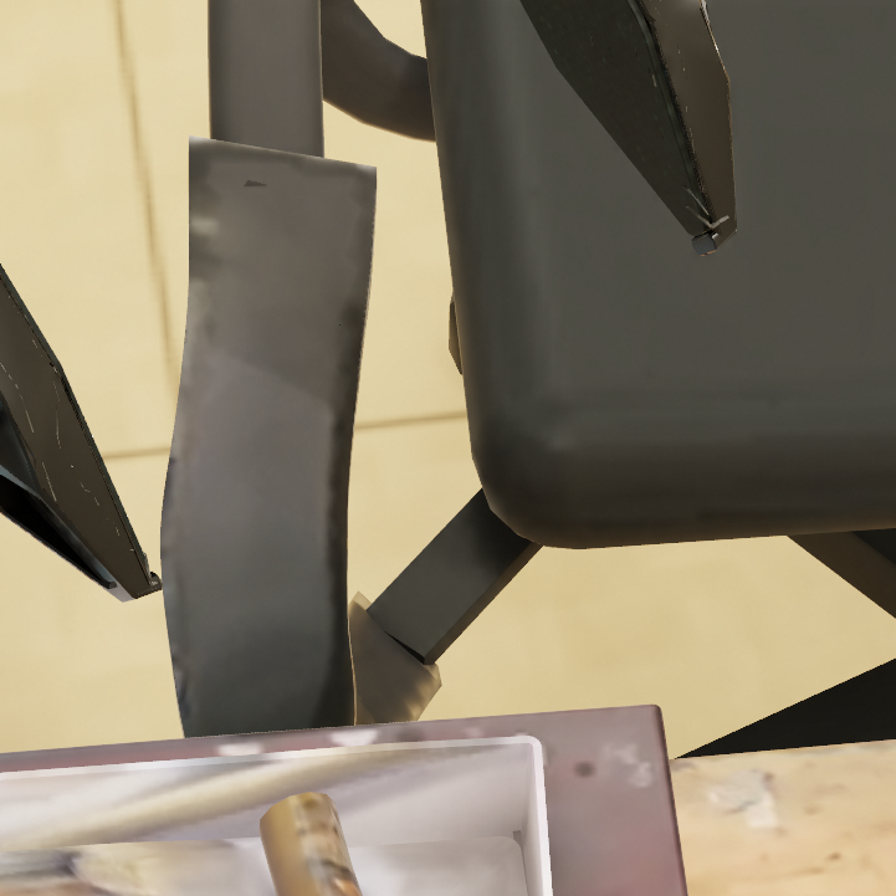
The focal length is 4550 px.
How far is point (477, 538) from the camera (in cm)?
133.9
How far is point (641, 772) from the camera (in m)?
0.720
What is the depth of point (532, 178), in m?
1.339
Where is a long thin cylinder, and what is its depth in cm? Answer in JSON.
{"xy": [310, 887], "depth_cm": 65.6}
